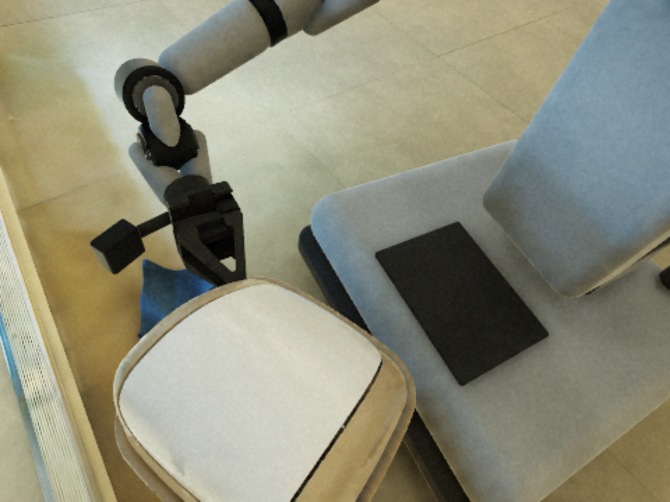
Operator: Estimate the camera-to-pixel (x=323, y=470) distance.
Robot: 9.5 inches
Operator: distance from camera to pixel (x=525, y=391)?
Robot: 18.9 inches
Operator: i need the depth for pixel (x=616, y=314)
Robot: 22.2 inches
